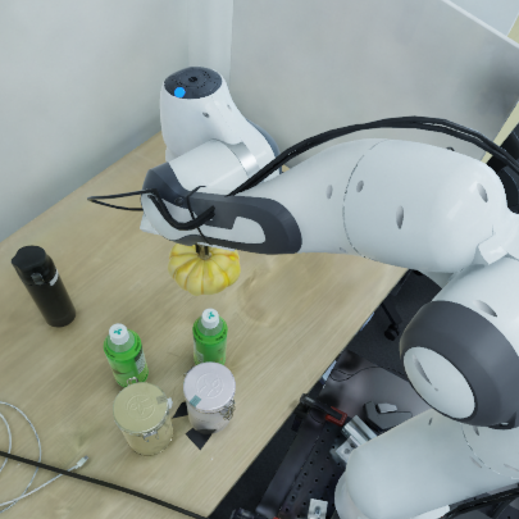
A grasp on the metal canister located at (145, 420) requires a jaw opening of about 9 cm.
Along the camera's viewing axis, the metal canister located at (145, 420) is 90 cm out.
The range from the camera to the pale pink canister located at (214, 400) is 94 cm.
